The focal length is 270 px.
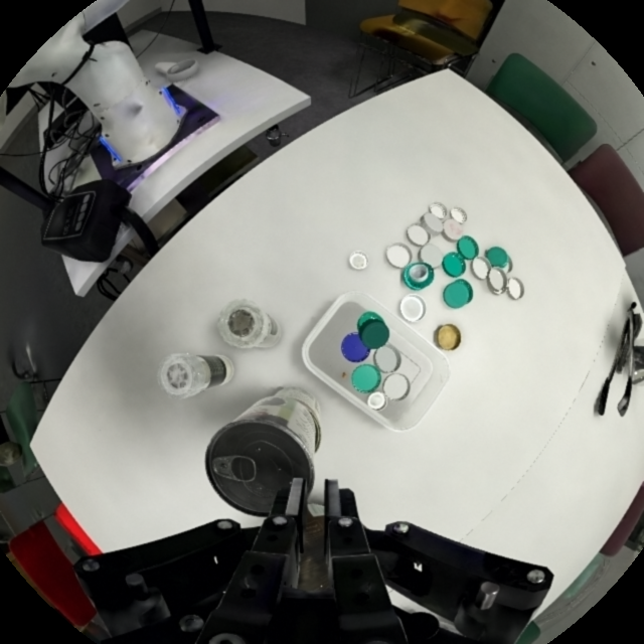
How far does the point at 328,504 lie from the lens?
0.091 meters

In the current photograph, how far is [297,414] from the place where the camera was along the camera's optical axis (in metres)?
0.214

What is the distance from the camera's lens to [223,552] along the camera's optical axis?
6.3cm

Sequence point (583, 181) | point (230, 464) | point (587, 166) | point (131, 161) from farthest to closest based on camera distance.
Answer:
1. point (583, 181)
2. point (587, 166)
3. point (131, 161)
4. point (230, 464)

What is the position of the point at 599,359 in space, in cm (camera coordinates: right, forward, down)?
(62.6, 37.7, 8.5)

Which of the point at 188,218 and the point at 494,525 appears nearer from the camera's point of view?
the point at 494,525

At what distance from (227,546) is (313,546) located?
0.279m

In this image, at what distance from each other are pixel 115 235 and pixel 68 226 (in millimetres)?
99

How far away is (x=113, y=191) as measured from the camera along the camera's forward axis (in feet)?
1.078

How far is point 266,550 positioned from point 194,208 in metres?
0.737

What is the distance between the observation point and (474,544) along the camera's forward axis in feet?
1.107

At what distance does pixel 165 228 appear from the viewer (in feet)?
2.231

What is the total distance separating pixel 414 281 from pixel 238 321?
0.821 feet

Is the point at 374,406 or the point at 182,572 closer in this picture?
the point at 182,572

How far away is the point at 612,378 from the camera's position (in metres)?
0.366

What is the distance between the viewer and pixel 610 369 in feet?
1.229

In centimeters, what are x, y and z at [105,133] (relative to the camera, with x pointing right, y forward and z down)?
(-38.3, 28.4, -33.4)
